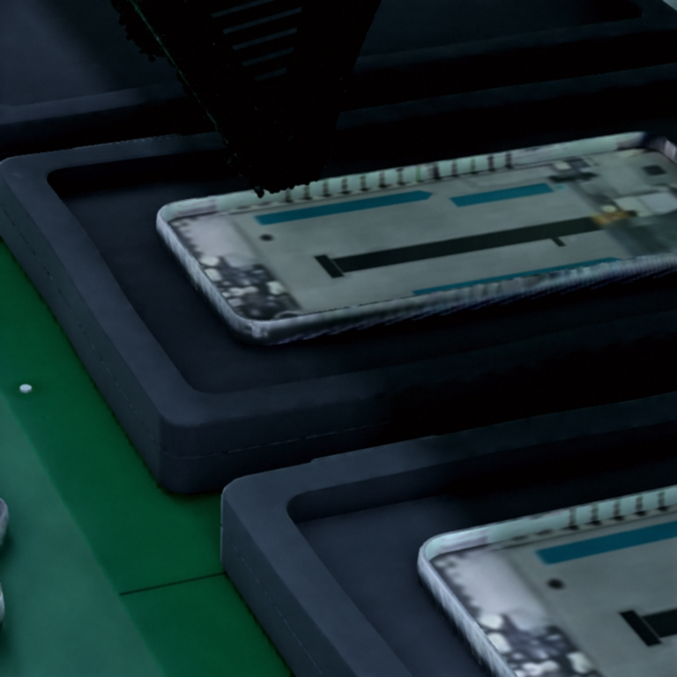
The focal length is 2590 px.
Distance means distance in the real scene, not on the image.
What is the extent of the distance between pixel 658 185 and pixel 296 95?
0.202 m

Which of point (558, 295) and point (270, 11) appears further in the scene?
point (558, 295)

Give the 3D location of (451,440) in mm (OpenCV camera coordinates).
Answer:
(28, 25, 635)

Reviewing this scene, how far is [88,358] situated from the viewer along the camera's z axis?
69.6 cm

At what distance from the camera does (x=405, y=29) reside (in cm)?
88.5

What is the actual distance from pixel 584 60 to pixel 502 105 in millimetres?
62

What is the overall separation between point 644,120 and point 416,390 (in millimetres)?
203

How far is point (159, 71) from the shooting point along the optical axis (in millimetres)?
847

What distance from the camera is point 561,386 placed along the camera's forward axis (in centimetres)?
68.0

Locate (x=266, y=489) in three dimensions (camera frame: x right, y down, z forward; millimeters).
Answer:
(-17, 36, 614)

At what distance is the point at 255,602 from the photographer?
60.3cm

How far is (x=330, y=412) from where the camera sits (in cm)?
65.3

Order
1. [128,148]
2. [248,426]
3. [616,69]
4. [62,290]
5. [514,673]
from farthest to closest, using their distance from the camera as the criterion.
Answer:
[616,69]
[128,148]
[62,290]
[248,426]
[514,673]

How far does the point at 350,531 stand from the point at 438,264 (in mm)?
133

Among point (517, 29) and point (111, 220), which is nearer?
point (111, 220)

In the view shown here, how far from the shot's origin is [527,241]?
743mm

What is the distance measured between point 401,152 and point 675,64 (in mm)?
104

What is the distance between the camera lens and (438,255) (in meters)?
0.734

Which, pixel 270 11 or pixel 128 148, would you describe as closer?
pixel 270 11

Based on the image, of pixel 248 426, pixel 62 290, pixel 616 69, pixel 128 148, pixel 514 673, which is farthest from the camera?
pixel 616 69

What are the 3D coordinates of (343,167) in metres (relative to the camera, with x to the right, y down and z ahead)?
(0.001, -0.052, 0.790)

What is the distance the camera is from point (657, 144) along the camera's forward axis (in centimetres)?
80.0

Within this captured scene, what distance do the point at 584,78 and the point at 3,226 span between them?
0.196m
